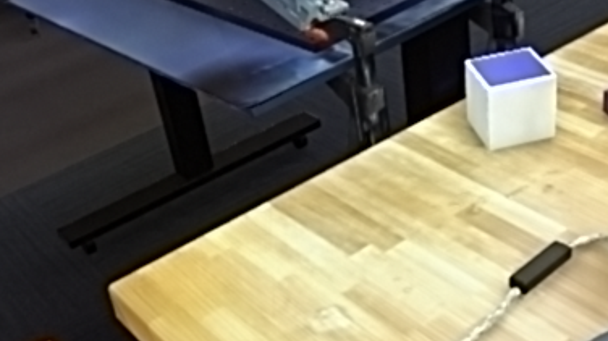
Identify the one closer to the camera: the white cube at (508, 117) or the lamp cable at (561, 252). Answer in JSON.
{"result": "lamp cable"}
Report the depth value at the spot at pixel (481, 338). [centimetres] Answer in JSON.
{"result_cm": 70.3}
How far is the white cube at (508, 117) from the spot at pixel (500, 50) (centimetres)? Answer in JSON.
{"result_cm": 38.6}
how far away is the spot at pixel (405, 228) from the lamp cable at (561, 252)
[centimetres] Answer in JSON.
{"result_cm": 15.0}
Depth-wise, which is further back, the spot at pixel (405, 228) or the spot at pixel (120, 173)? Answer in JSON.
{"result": "spot at pixel (120, 173)"}
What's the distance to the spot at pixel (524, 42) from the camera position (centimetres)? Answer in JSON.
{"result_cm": 277.5}
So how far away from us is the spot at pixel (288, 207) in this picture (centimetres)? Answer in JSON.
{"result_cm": 89.6}
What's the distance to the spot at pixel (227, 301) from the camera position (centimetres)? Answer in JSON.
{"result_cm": 78.5}
